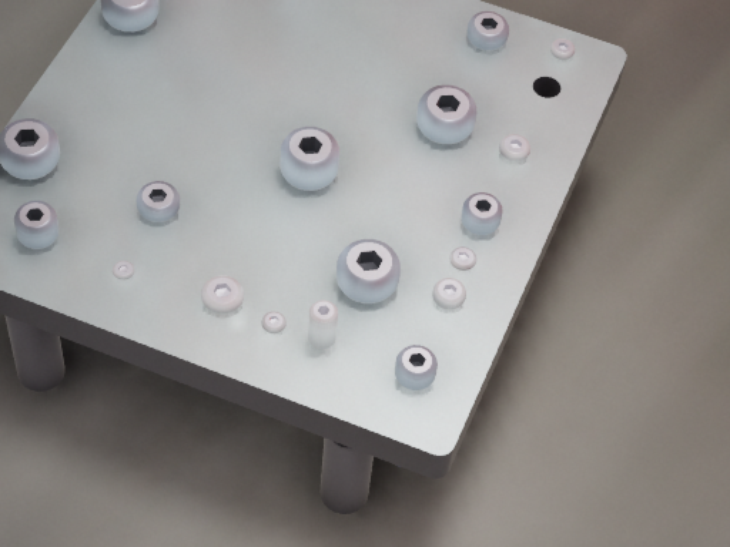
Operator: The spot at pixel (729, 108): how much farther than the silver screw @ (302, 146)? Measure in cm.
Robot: 7.3 cm
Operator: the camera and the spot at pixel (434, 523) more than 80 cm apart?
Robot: no
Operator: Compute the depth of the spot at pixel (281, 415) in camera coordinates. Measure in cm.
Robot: 31.4 cm
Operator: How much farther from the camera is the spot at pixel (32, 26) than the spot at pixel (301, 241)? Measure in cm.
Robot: 8.2 cm
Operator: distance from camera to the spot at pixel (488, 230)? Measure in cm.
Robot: 33.1 cm
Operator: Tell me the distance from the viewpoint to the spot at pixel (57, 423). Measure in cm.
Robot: 34.7 cm
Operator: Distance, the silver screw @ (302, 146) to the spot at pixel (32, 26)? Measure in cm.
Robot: 10.9 cm
